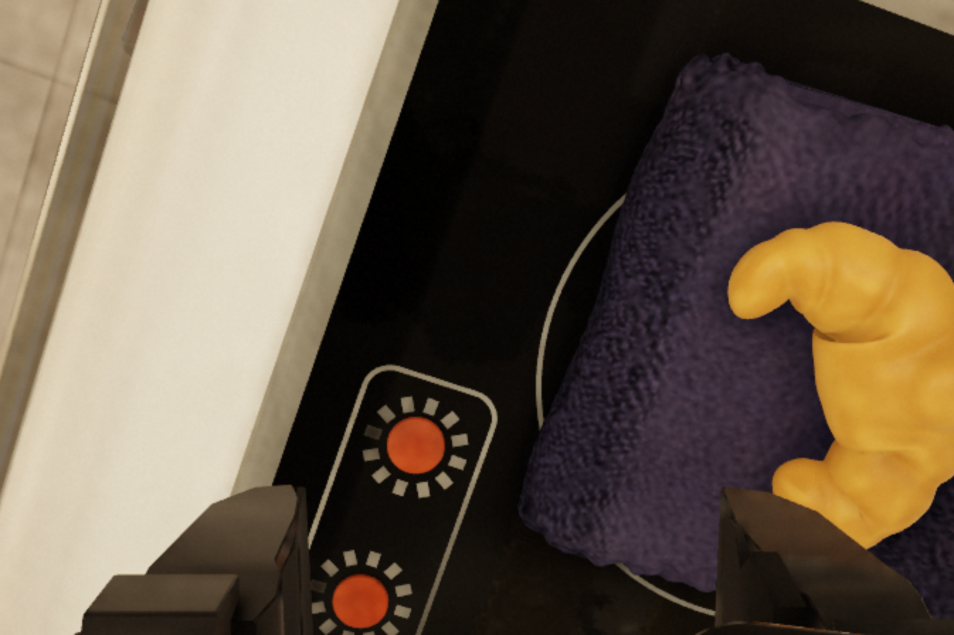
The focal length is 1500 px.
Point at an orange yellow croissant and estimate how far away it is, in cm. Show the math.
Pixel: (893, 421)
Opposite edges: (839, 222), (910, 525)
Size in pixels = √((910 − 839)² + (525 − 222)²) = 311 px
Physical size ≈ 5.9 cm
Depth = focal length × physical size / size in pixels = 1500 × 5.9 / 311 = 28.5 cm
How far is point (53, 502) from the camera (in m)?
0.316
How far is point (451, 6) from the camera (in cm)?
28.9
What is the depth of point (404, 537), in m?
0.316
